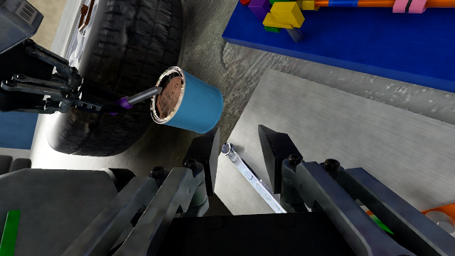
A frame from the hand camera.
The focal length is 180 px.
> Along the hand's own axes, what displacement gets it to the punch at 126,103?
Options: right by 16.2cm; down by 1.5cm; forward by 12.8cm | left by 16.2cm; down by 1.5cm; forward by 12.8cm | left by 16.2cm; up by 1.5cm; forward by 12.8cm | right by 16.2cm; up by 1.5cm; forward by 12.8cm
left by 16.2cm; down by 1.5cm; forward by 12.8cm
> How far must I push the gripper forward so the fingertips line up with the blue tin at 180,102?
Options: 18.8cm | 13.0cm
13.0cm
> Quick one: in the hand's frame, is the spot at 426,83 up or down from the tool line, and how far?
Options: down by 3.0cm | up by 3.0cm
up by 3.0cm
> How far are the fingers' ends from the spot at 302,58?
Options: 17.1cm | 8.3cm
17.1cm
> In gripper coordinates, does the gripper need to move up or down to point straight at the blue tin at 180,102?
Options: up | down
down
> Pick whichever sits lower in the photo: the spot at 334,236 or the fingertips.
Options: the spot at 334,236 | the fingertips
the spot at 334,236
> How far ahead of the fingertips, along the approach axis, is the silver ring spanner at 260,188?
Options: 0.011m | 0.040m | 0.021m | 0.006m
0.040m
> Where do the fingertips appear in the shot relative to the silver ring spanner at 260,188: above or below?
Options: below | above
above
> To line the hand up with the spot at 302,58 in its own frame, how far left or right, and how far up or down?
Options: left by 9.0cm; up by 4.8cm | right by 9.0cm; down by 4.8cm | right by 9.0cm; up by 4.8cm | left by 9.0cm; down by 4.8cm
right by 9.0cm; up by 4.8cm
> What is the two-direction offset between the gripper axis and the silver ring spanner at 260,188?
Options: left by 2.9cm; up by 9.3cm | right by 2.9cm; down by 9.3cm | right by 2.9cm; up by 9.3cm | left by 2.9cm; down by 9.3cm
right by 2.9cm; down by 9.3cm
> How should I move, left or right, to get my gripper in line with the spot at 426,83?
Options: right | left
right
